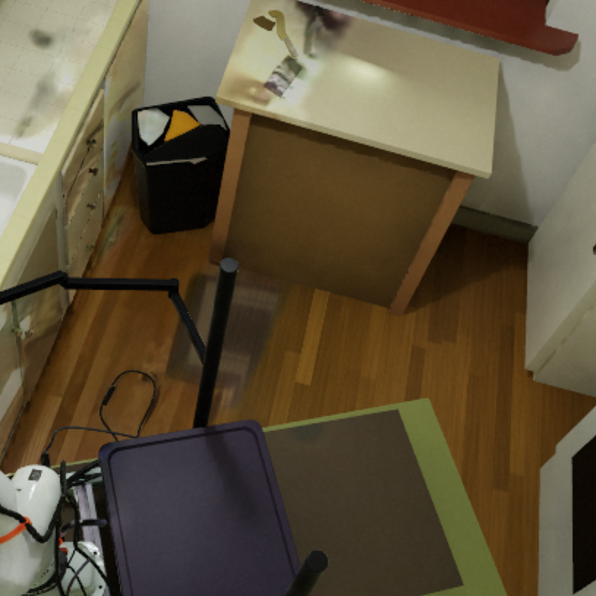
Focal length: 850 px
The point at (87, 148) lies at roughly 9.4 ft from the camera.
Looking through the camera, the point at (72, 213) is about 9.4 ft away.
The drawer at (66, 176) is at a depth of 8.8 ft.
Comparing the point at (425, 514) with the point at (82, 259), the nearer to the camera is the point at (425, 514).
